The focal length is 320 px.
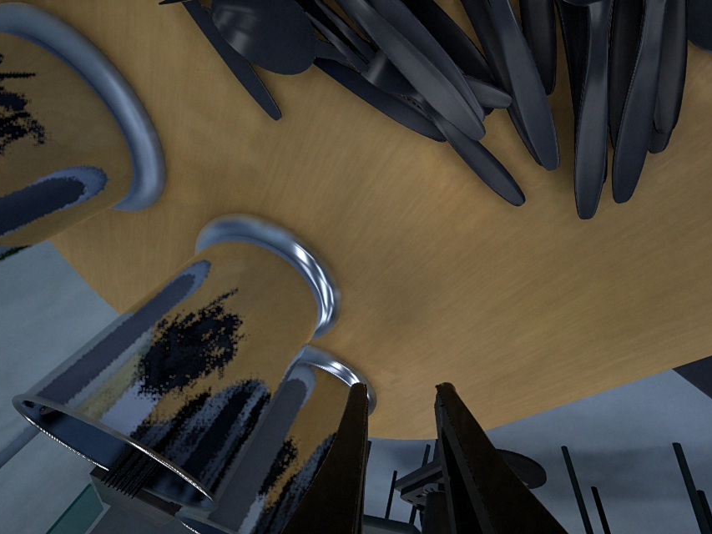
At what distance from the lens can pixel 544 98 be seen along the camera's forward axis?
0.14m

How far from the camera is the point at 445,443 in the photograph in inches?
4.01

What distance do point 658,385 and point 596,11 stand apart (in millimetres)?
1554

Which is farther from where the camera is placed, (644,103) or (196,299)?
(196,299)

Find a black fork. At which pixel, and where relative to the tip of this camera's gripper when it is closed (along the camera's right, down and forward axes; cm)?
(388, 78), offset (-0.1, -13.5, 3.9)

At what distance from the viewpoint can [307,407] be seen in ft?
1.08

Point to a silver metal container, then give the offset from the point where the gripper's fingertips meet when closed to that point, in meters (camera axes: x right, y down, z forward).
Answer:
[134, 385], offset (-0.130, 0.016, 0.059)

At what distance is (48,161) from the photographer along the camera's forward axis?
0.21 meters

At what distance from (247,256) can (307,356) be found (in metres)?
0.15

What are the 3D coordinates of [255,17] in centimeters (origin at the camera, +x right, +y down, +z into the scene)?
(-4.8, -12.1, 16.0)

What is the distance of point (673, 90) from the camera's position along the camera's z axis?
0.417 ft

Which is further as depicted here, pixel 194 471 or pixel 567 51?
pixel 194 471

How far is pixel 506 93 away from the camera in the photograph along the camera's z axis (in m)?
0.15

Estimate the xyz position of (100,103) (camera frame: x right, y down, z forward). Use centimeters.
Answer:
(-17.5, -11.3, 23.3)

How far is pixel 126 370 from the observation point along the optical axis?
0.583ft

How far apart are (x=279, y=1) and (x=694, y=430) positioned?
6.272ft

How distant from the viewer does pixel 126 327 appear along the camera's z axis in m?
0.20

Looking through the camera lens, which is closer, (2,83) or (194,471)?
(194,471)

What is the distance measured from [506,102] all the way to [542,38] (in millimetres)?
28
